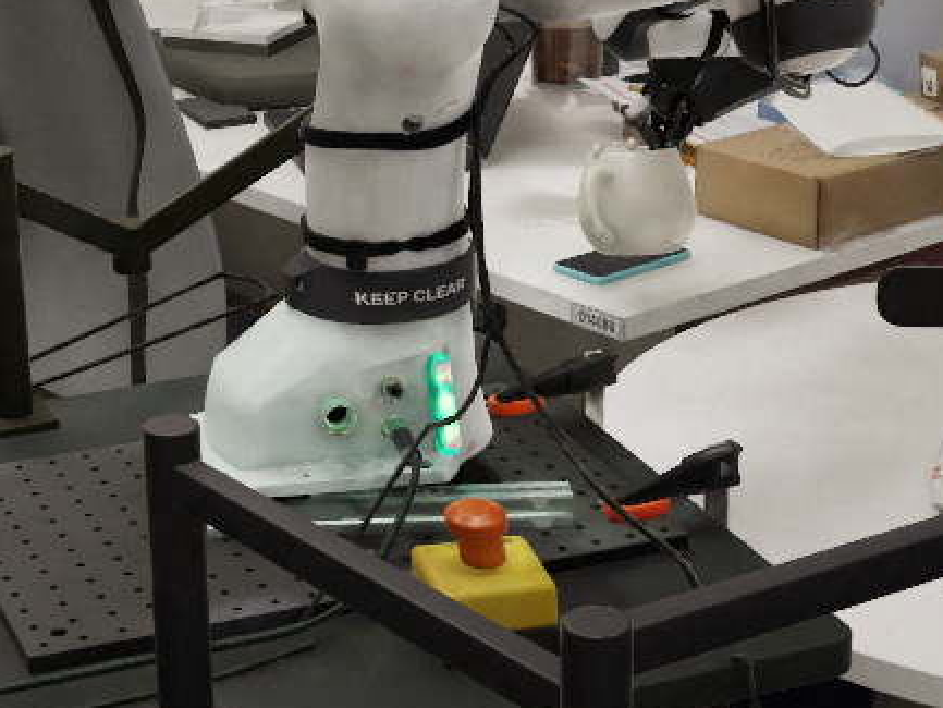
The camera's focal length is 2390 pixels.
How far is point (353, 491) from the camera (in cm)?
163.8
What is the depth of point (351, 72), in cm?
152.9
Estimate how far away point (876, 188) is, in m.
2.541
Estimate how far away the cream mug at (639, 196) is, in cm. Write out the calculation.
Actual span ~ 11.3 cm
Opposite edges: (577, 196), (694, 196)
Span in the image = 694 - 577 = 117 px
Distance = focal length * actual span / span in the image = 2390 * 11.3 / 117 = 230.8 cm
